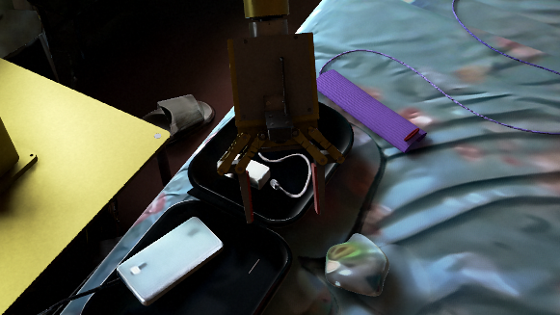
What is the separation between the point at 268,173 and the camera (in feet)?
2.853

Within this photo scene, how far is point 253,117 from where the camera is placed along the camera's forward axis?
64.5cm

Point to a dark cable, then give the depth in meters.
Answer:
[61,303], 0.707 meters

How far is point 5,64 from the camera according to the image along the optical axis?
3.932 ft

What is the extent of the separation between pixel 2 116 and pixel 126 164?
0.273 m

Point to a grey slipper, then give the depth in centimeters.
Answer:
(172, 117), 143.2 centimeters

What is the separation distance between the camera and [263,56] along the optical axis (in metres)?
0.634

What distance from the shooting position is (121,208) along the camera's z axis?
1323 millimetres

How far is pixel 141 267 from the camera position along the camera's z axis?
742mm

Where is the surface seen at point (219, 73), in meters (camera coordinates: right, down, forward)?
(-0.165, -0.227, 1.622)

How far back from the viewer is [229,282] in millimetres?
760

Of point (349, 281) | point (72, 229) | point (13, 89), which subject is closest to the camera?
point (349, 281)

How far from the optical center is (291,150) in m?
0.925

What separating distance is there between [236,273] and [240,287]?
23mm

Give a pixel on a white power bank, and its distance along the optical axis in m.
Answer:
[187,244], 0.779 m

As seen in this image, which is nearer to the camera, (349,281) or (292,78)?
(292,78)

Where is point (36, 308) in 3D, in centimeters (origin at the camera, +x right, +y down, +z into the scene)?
(-41.5, 25.7, 102.2)

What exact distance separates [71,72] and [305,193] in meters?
1.008

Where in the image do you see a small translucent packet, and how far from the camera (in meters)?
[358,269], 0.766 meters

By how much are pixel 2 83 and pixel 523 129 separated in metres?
0.952

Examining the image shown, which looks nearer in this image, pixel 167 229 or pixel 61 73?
pixel 167 229
